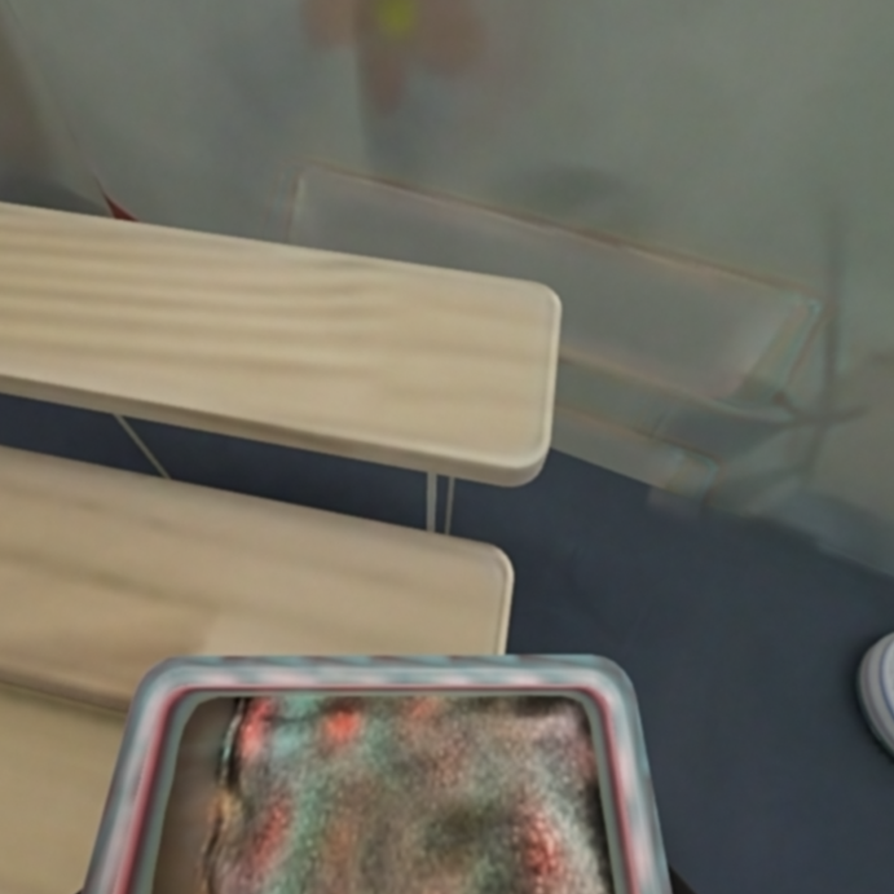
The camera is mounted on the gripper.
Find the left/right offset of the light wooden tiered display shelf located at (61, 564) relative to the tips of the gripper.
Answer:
left: 9.3 centimeters
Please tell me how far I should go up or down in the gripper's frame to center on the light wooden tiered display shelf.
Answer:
up: 0.3 centimeters
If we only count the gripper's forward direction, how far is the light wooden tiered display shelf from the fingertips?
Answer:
approximately 7.7 centimeters
